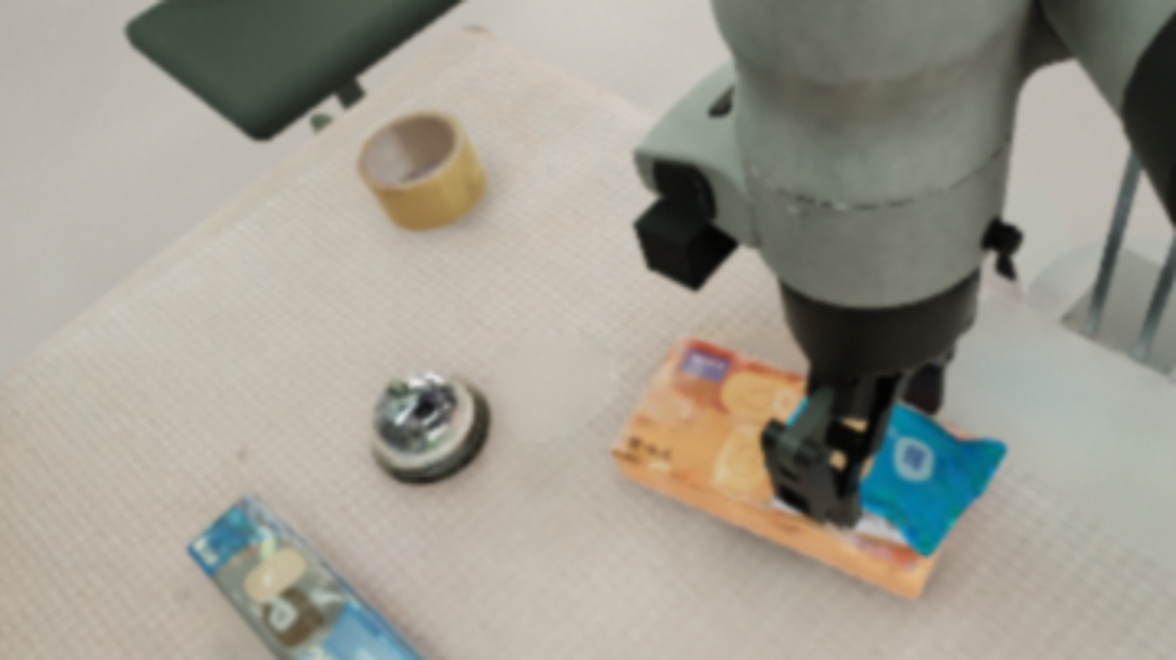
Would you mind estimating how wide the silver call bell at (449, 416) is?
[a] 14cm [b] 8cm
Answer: b
